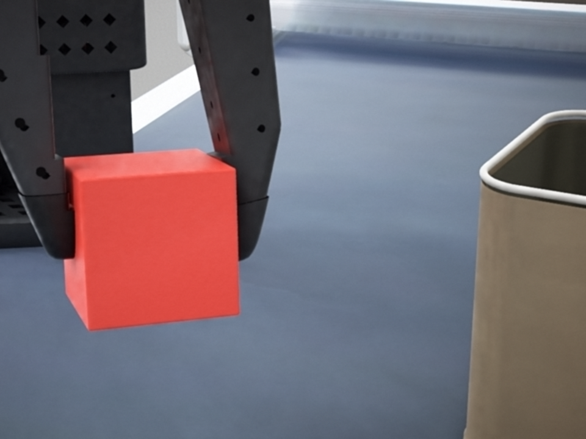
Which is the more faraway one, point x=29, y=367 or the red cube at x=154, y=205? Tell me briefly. Point x=29, y=367 is more distant.
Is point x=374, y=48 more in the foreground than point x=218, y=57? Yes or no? no
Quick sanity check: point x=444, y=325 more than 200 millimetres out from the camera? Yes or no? yes
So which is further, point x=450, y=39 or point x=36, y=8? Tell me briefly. I'd go with point x=450, y=39.
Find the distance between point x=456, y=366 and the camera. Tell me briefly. Around 381 millimetres.
